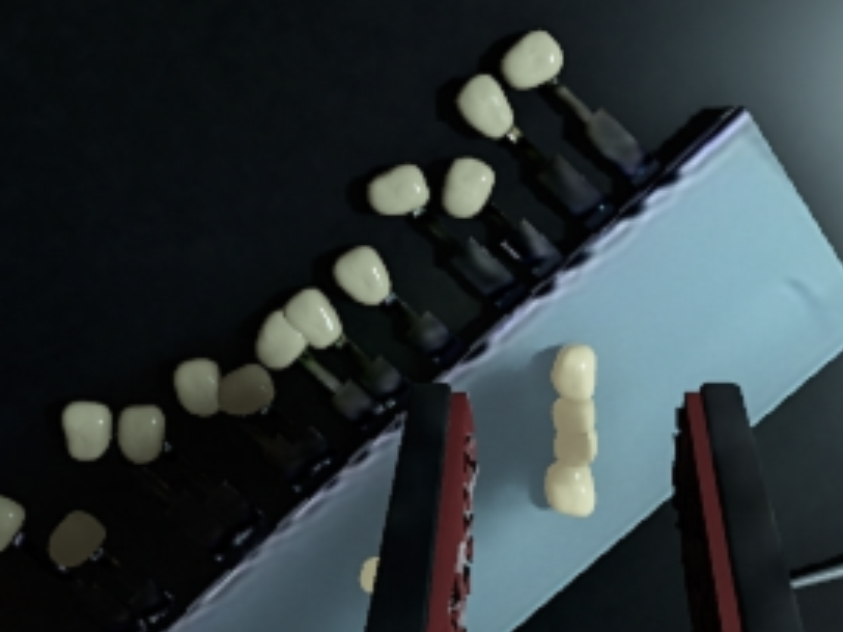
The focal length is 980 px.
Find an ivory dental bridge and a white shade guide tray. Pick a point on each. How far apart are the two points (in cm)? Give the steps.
Ivory dental bridge: pixel (564, 484), depth ≈ 16.3 cm
White shade guide tray: pixel (769, 309), depth ≈ 16.5 cm
Offset across the image ≈ 4.5 cm
Depth offset = 16.5 - 16.3 = 0.2 cm
Total distance = √(offset across the image² + depth offset²) = √(4.5² + 0.2²) = 4.5 cm
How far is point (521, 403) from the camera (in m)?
0.167
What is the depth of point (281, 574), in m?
0.172
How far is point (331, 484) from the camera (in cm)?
16.9
